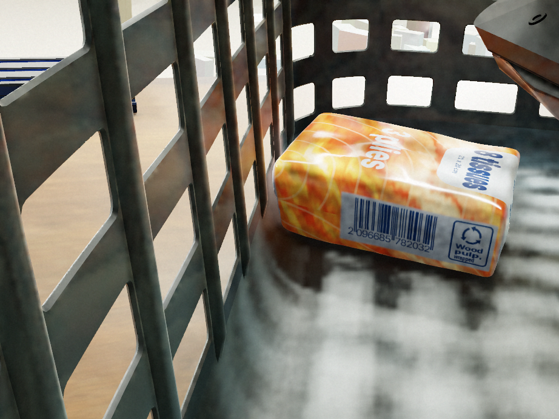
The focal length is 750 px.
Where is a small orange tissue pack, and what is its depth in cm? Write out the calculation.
Pixel: (390, 215)
Edge pixels: (273, 166), (511, 215)
Apparent size = √((511 − 273)² + (215 − 166)²) = 243 px
True size ≈ 7.2 cm
Distance = focal length × true size / apparent size = 750 × 7.2 / 243 = 22.2 cm
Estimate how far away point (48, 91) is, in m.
0.080
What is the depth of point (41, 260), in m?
0.273
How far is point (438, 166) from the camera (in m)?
0.230
